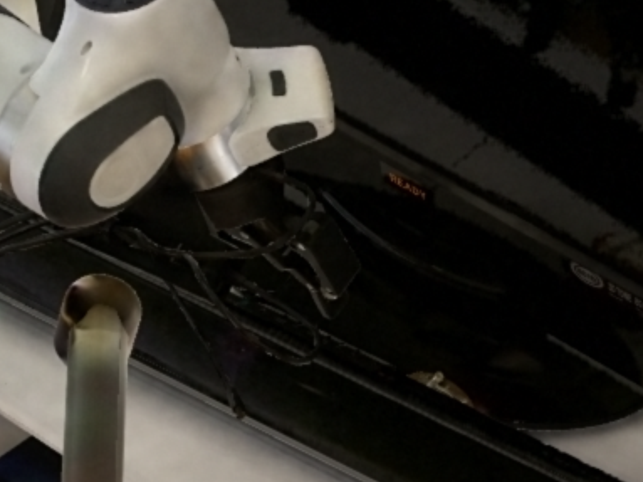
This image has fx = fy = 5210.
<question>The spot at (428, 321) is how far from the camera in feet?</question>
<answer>11.9</answer>
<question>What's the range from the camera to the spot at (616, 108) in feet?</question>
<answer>11.0</answer>
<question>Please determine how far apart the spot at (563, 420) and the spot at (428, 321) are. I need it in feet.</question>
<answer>0.5</answer>
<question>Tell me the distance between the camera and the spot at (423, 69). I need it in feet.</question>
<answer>11.5</answer>
